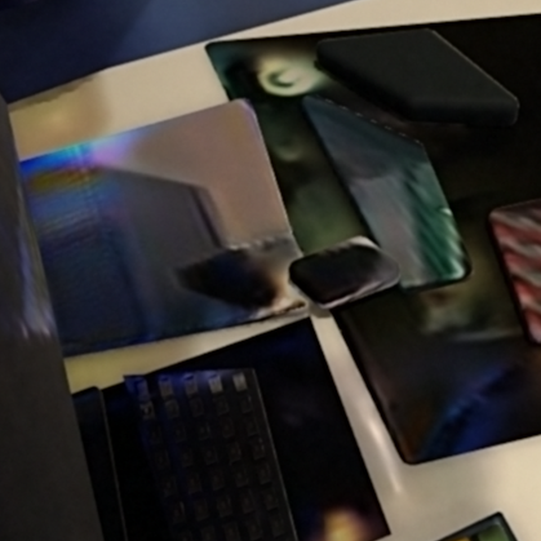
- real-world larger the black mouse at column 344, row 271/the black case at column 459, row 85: the black case
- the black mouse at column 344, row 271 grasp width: 3.9 cm
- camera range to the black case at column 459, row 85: 56.6 cm
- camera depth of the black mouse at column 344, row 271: 46.9 cm
